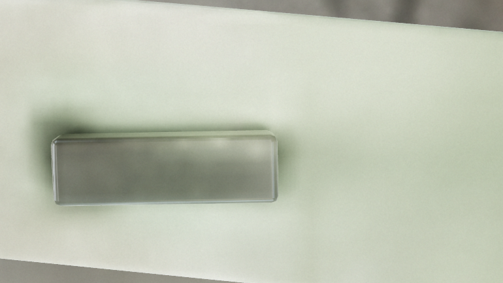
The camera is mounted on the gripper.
The longest measurement of the short bar is around 6 cm.
The real width of the short bar is roughly 2 cm.
